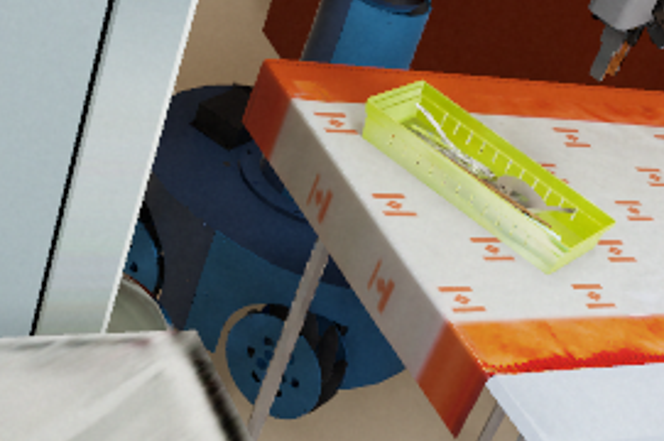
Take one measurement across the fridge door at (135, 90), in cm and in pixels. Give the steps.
Real size ~ 5.7 cm
Opposite edges: (90, 79), (168, 99)
Apparent size = sqrt((168 - 90)**2 + (99 - 79)**2) = 81 px
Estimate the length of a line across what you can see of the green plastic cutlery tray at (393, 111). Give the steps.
Real size ~ 31.0 cm
Opposite edges: (372, 95), (587, 252)
Apparent size = sqrt((587 - 372)**2 + (252 - 95)**2) = 266 px
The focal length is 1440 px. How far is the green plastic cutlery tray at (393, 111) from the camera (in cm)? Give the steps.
Distance from the camera = focal length * real size / apparent size = 1440 * 31.0 / 266 = 167.8 cm
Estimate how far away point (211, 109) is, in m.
2.405
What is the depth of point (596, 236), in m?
1.633
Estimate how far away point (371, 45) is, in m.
2.189
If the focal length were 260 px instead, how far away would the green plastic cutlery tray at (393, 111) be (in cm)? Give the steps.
Distance from the camera = focal length * real size / apparent size = 260 * 31.0 / 266 = 30.3 cm
